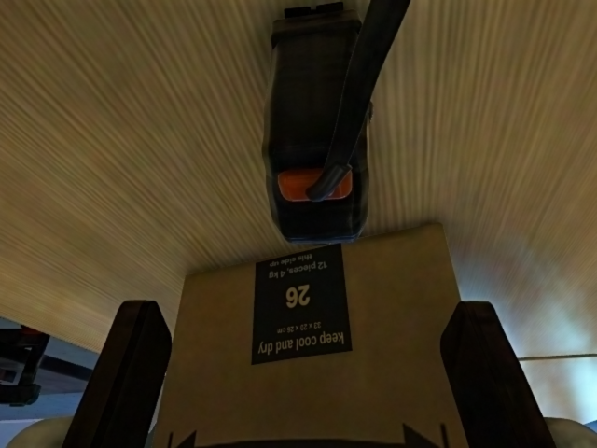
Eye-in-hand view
how far forward must the claw go to be level with the spot at pixel (477,294)
approx. 14.6 cm
If you want to line up with the spot at pixel (217,330), is it a left or a right move?
left
Lateral offset direction of the spot at pixel (477,294) relative to the TCP: left or right?
right
how far the spot at pixel (214,249) from gripper fingers
approx. 19.1 cm
In the approach direction, what's the distance between the fingertips and the spot at pixel (217,330)?
approx. 7.9 cm
